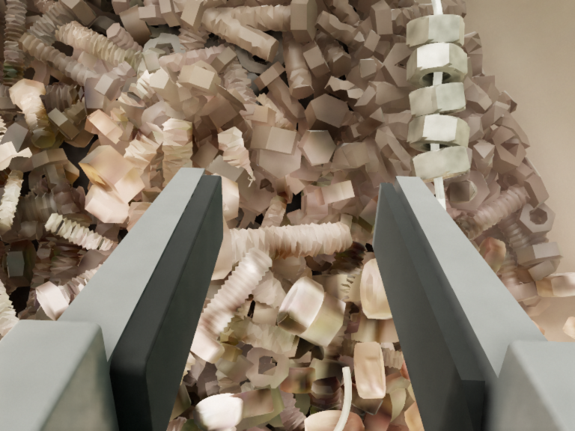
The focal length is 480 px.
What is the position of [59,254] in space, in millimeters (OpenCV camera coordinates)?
(-70, 12, 145)

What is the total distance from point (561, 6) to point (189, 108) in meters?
0.13

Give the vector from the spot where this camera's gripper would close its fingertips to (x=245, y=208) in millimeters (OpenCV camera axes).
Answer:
(-15, -1, 69)

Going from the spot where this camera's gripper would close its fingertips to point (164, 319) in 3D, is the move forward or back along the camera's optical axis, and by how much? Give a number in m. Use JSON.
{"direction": "back", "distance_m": 0.037}

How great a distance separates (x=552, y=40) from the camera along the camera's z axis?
0.16 metres

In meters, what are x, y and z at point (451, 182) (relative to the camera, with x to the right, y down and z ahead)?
(0.049, -0.010, 0.141)

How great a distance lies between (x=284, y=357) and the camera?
0.468 ft

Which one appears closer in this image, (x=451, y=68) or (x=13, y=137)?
(x=451, y=68)

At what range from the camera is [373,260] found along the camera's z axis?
0.432 ft

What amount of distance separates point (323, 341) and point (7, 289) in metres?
0.10

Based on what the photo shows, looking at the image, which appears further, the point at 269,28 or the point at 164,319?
the point at 269,28

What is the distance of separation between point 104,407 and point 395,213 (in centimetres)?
4.6

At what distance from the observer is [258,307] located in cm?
14.1

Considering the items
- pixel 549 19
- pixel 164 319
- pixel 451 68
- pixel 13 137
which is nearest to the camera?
pixel 164 319

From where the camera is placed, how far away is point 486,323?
0.150 ft

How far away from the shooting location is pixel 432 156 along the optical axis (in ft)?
0.39

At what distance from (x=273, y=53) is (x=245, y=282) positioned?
0.08 m

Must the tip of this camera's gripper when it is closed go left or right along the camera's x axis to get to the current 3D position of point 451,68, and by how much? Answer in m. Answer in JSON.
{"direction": "right", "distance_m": 0.039}

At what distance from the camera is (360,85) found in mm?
146

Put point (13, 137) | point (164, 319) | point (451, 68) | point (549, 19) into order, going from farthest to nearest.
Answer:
point (549, 19) > point (13, 137) > point (451, 68) > point (164, 319)

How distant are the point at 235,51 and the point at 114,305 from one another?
0.409 ft

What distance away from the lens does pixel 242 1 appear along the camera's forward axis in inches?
6.04

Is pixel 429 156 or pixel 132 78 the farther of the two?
pixel 132 78

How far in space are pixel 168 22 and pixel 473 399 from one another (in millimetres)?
147

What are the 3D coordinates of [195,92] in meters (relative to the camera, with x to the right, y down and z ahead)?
(-0.026, -0.035, 0.136)

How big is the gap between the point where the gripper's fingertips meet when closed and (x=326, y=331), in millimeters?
49

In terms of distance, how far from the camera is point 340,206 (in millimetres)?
165
